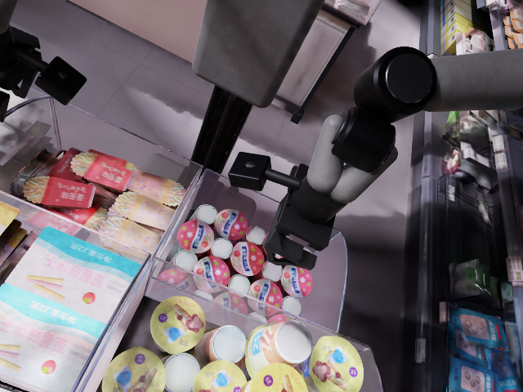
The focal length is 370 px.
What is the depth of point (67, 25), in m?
1.854
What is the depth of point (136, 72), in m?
1.859
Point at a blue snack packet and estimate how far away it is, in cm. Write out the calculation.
Pixel: (485, 332)
Edge pixels: (475, 344), (482, 313)
Span in pixels = sqrt((482 - 475)^2 + (344 - 313)^2) = 32 px
Actual span ≈ 13.4 cm
Depth = focal length * actual span / span in pixels = 370 * 13.4 / 32 = 154.9 cm
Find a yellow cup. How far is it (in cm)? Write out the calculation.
Pixel: (183, 320)
Edge pixels: (151, 333), (204, 315)
Span in pixels = sqrt((204 - 151)^2 + (333 - 315)^2) = 56 px
Actual span ≈ 7.0 cm
Depth = focal length * actual span / span in pixels = 370 * 7.0 / 56 = 46.2 cm
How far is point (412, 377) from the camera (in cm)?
143.6
